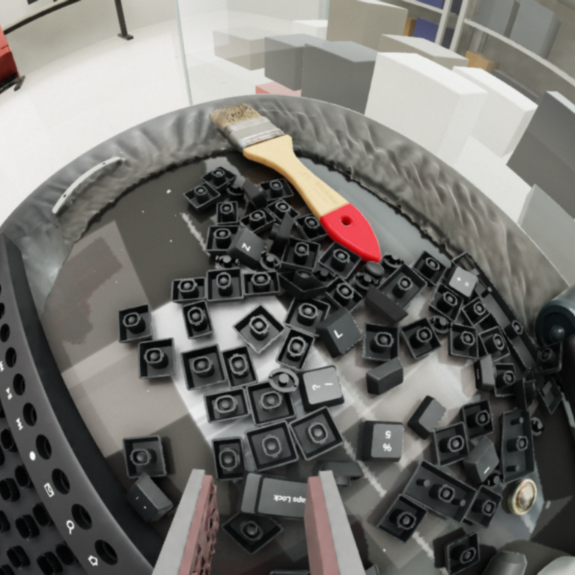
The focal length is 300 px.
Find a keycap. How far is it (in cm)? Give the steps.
Pixel: (303, 287)
Endpoints: (285, 271), (318, 296)
Apparent size = √((318 − 285)² + (296 − 271)²) = 41 px
Real size ≈ 1.9 cm
Depth = focal length × real size ÷ apparent size = 300 × 1.9 ÷ 41 = 13.9 cm
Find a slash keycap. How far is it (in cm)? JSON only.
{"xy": [326, 392], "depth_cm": 11.6}
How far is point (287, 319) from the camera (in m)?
0.136
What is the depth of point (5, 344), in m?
0.108
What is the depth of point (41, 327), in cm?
13.5
